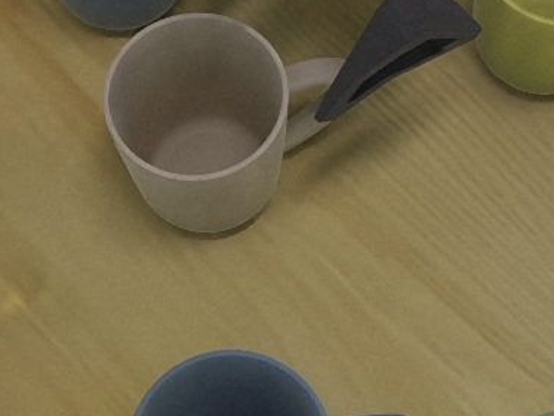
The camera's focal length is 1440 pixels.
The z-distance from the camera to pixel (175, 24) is 69.7cm.
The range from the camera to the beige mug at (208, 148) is 77.6cm.
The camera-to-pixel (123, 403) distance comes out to 73.0cm.
